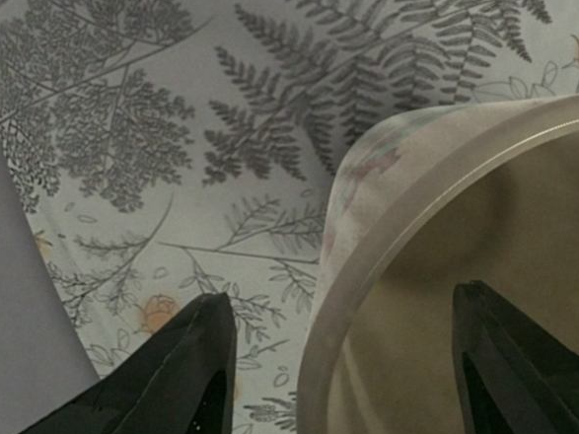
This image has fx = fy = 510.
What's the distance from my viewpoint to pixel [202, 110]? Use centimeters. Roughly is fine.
~19 centimeters.
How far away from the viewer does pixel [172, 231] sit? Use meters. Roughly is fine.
~0.21 meters.
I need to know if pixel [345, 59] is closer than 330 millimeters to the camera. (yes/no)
Yes.
